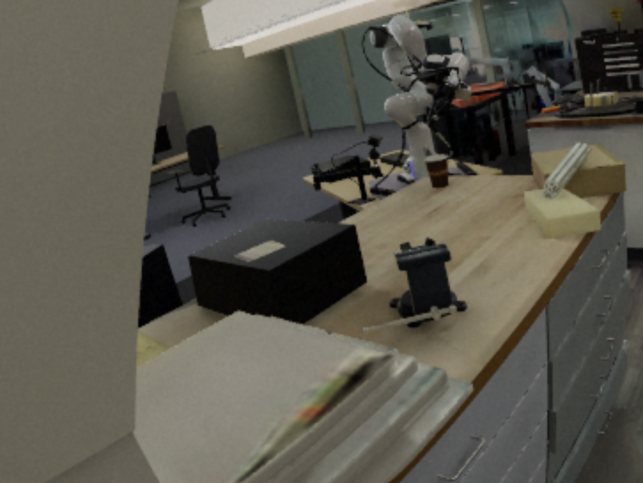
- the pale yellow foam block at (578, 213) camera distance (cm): 112.5
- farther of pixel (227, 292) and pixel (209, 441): pixel (227, 292)
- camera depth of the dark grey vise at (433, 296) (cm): 86.7
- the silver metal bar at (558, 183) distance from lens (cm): 125.8
